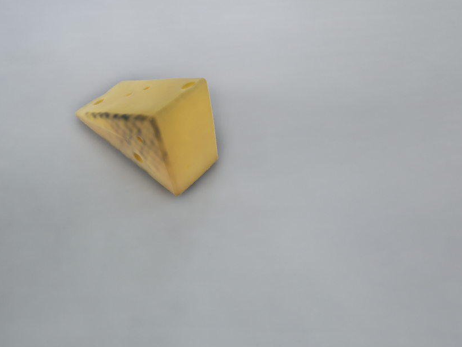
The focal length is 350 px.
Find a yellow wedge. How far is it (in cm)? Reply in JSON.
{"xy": [175, 141], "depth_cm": 15.1}
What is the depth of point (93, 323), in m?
0.138
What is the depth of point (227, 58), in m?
0.225
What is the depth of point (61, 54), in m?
0.208
